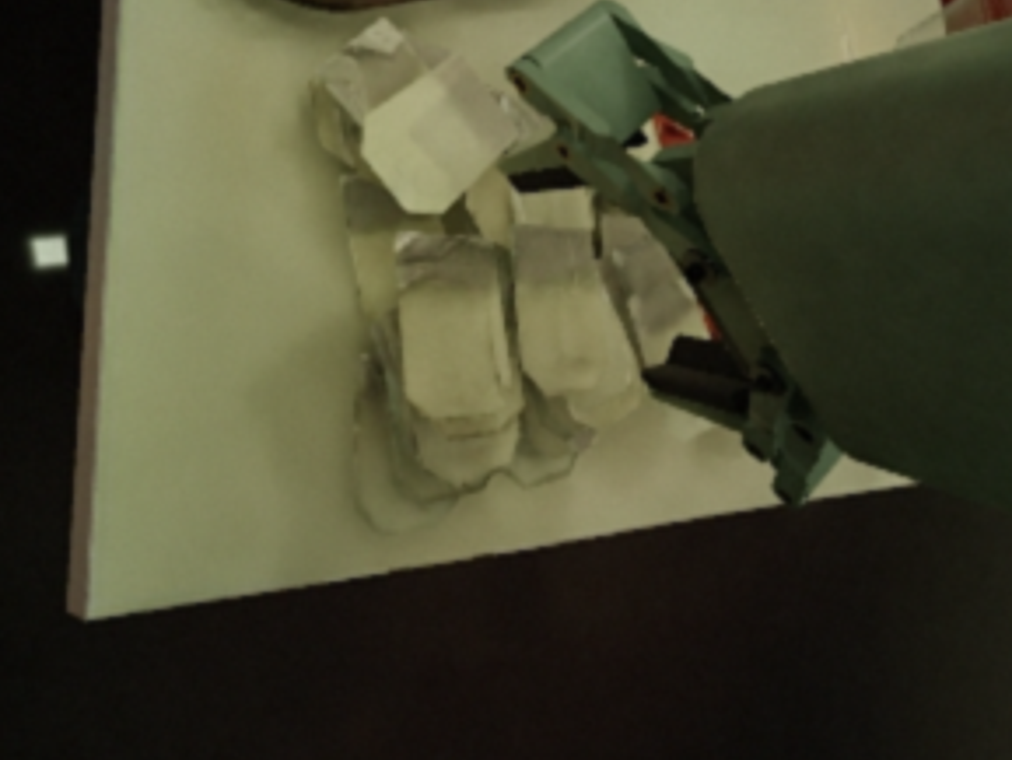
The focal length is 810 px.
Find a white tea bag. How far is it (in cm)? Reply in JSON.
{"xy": [435, 138], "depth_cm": 27.8}
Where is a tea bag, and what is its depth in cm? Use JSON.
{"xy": [432, 495], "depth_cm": 27.6}
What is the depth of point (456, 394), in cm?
25.5
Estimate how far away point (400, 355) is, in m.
0.258
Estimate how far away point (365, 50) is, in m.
0.274
